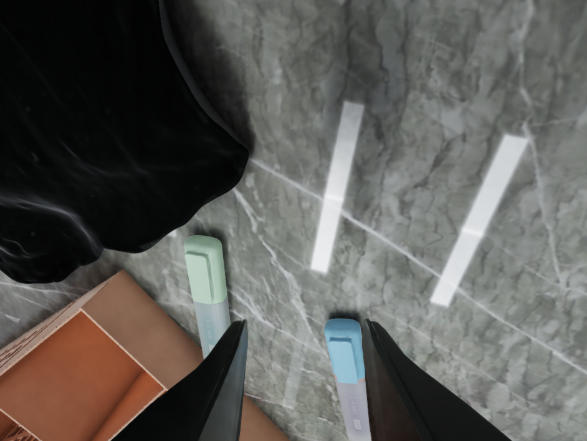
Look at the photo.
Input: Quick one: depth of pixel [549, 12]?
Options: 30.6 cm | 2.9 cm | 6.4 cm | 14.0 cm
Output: 14.0 cm
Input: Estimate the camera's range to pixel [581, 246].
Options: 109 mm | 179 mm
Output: 179 mm
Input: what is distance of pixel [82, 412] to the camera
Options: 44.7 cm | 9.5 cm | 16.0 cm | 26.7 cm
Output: 26.7 cm
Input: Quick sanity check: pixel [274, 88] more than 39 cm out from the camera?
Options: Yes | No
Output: No
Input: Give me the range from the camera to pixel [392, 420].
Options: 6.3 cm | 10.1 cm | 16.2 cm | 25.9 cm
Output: 10.1 cm
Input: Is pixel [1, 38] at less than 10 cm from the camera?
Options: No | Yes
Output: No
